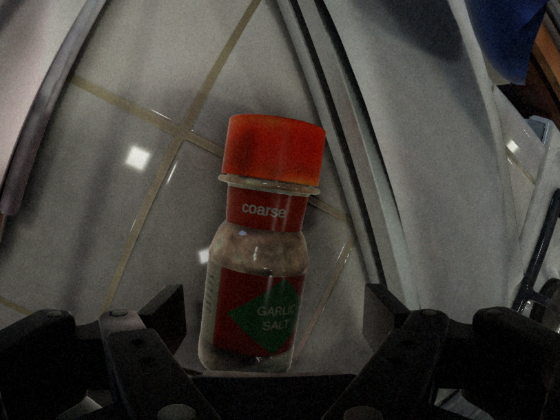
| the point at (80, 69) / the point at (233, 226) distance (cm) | 10.2 |
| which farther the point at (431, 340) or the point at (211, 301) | point at (211, 301) |
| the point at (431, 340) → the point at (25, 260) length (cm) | 16.9 |
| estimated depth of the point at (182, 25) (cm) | 15.7 |
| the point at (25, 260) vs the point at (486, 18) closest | point at (486, 18) |
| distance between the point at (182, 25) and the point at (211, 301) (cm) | 13.0 |
